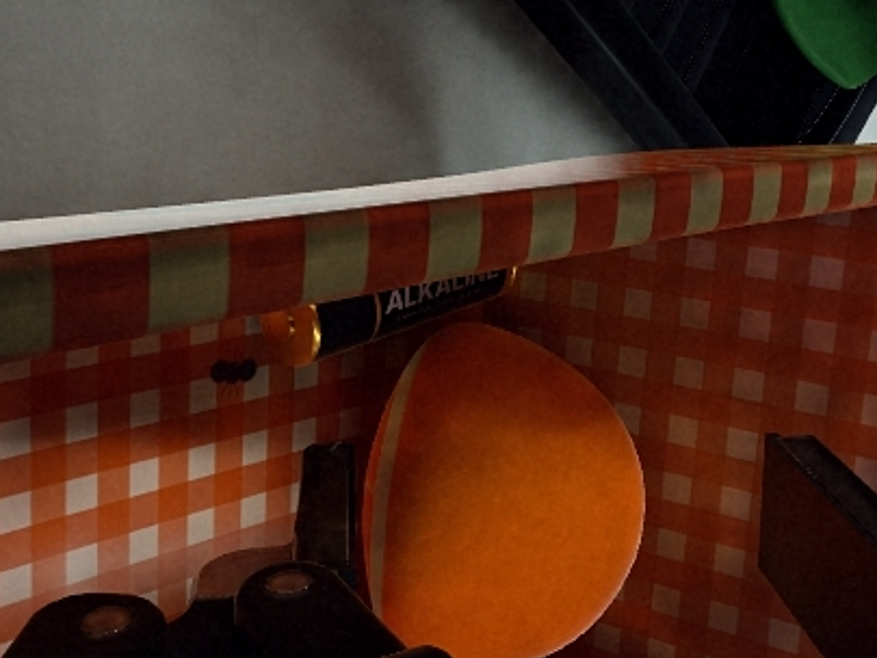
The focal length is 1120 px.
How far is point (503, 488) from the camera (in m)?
0.161
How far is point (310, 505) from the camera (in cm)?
14.1
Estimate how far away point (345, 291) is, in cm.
6.9
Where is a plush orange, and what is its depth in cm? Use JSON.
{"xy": [538, 527], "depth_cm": 16.2}
